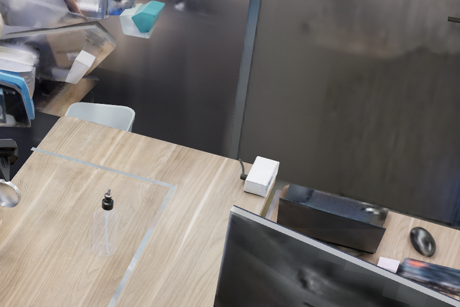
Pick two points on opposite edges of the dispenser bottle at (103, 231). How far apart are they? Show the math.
Actual size ≈ 7.1 cm
Opposite edges: (92, 230), (118, 233)
Size in the image = √((118 − 92)² + (233 − 230)²) = 26 px
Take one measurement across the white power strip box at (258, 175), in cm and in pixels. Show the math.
Actual size ≈ 8.1 cm
Opposite edges: (249, 171), (273, 182)
Size in the image = √((273 − 249)² + (182 − 171)²) = 26 px
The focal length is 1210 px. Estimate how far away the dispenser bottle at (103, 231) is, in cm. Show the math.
Depth = focal length × actual size ÷ size in the image = 1210 × 7.1 ÷ 26 = 330.4 cm
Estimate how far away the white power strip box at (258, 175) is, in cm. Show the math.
Depth = focal length × actual size ÷ size in the image = 1210 × 8.1 ÷ 26 = 377.0 cm
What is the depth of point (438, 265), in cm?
345.5
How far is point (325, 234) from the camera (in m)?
3.48
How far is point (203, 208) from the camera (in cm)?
354.6
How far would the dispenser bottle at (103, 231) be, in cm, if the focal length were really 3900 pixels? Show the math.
Depth = focal length × actual size ÷ size in the image = 3900 × 7.1 ÷ 26 = 1065.0 cm
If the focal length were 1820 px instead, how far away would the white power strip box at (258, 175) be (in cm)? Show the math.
Depth = focal length × actual size ÷ size in the image = 1820 × 8.1 ÷ 26 = 567.0 cm
